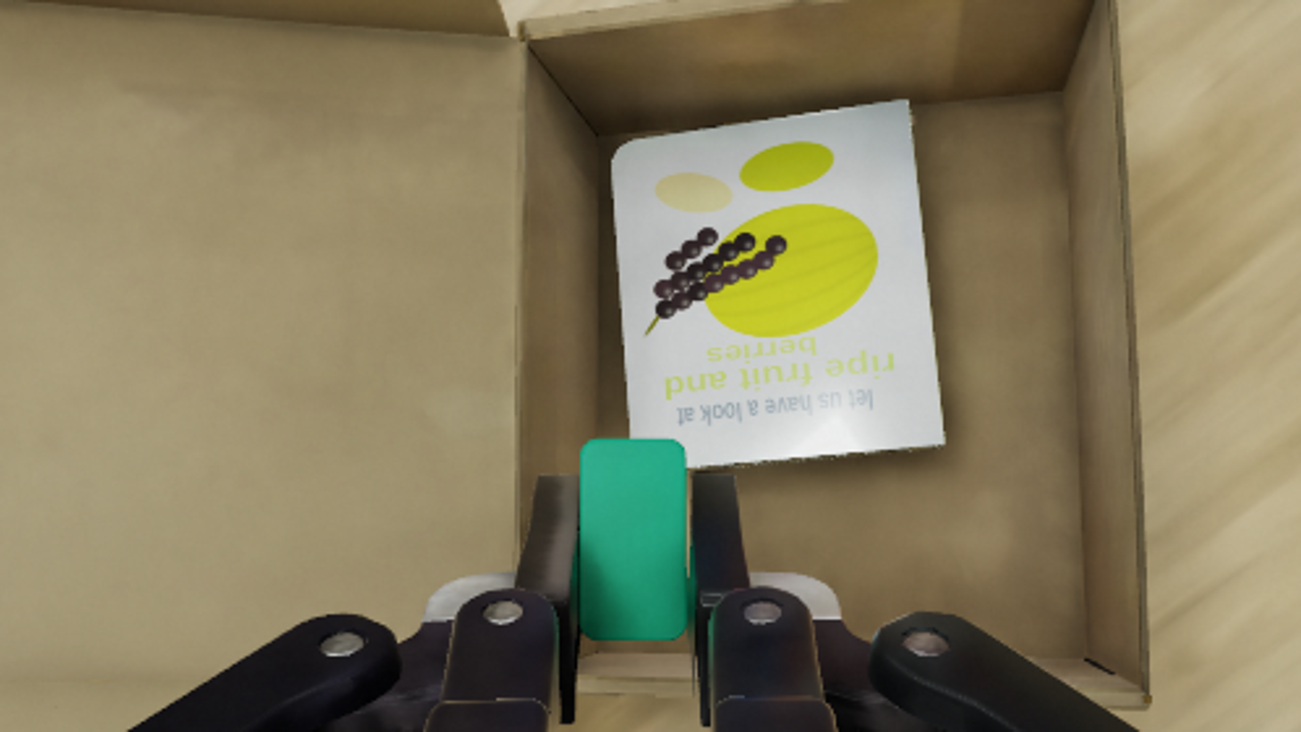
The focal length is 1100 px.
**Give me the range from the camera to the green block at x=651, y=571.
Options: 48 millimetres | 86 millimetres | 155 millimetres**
155 millimetres

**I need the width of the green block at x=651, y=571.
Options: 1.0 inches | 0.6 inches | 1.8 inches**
0.6 inches

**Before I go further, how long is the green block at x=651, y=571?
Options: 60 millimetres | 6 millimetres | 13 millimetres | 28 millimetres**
28 millimetres

